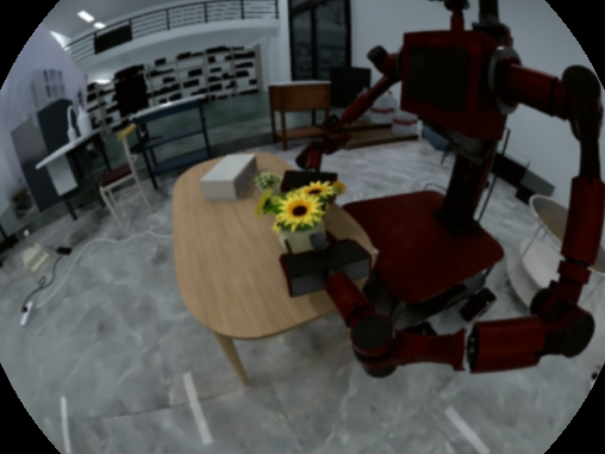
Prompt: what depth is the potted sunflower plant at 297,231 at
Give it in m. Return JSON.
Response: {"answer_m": 0.514}

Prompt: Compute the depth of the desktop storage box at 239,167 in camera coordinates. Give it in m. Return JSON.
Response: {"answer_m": 0.803}

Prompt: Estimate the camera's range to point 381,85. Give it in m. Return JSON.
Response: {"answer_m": 0.809}

